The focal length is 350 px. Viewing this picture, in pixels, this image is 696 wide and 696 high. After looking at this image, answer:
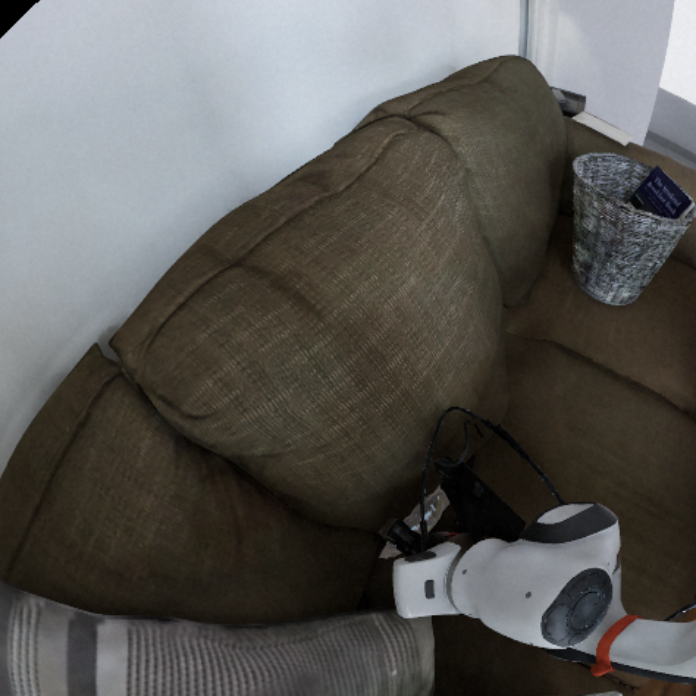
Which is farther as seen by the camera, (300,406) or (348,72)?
(348,72)

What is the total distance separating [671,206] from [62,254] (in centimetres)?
100.8

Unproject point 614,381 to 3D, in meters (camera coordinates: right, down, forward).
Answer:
(0.529, 0.055, 0.543)

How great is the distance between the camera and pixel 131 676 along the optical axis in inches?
5.21

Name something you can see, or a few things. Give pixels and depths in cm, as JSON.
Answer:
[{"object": "couch", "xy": [231, 353], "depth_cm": 27.5}, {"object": "grey wicker basket", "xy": [580, 197], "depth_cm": 52.6}]

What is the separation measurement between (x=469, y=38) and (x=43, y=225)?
4.576 feet

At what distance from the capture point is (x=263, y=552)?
321 mm

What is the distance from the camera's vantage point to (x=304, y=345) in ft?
0.988

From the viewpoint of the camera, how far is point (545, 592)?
0.563 feet

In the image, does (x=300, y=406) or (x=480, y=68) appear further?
(x=480, y=68)

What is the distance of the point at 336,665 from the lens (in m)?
0.225

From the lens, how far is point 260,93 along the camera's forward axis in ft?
1.418

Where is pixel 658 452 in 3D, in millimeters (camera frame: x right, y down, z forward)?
(573, 182, 434)

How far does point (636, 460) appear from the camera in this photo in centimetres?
44.1

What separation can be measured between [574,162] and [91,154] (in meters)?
0.802

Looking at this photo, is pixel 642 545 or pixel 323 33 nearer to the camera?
pixel 642 545

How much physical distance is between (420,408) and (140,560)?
323mm

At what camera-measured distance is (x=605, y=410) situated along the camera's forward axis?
513 millimetres
